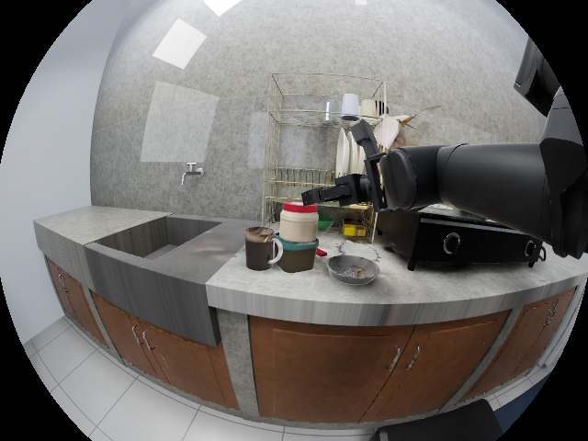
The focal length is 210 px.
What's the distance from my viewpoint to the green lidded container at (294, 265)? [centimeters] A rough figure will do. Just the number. 46
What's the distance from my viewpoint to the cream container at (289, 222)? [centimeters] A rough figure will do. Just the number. 45
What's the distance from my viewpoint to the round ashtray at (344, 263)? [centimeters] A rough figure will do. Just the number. 52
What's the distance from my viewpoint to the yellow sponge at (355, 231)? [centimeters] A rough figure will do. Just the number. 76
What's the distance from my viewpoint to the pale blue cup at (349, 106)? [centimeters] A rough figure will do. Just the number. 62
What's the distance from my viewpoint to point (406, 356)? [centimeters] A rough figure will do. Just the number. 42
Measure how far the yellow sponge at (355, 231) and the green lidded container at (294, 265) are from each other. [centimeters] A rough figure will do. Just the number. 38
